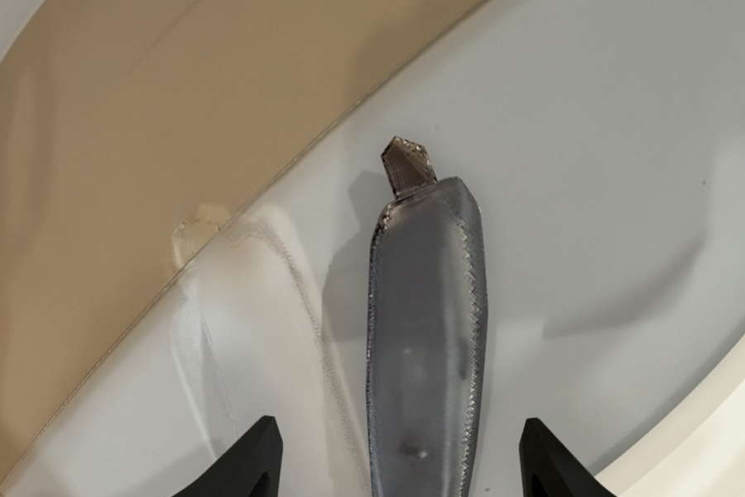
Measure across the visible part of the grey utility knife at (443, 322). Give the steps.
Actual size ≈ 3.3 cm
Opposite edges: (367, 321), (487, 324)
Size in the image = sqrt((487 - 367)^2 + (324 - 321)^2) = 120 px
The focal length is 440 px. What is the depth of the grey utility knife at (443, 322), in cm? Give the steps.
Distance from the camera = focal length * actual size / size in the image = 440 * 3.3 / 120 = 12.1 cm
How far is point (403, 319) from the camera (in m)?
0.112
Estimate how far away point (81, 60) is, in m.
0.123
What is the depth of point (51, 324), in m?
0.126
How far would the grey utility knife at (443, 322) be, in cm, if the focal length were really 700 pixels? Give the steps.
Distance from the camera = focal length * actual size / size in the image = 700 * 3.3 / 120 = 19.2 cm
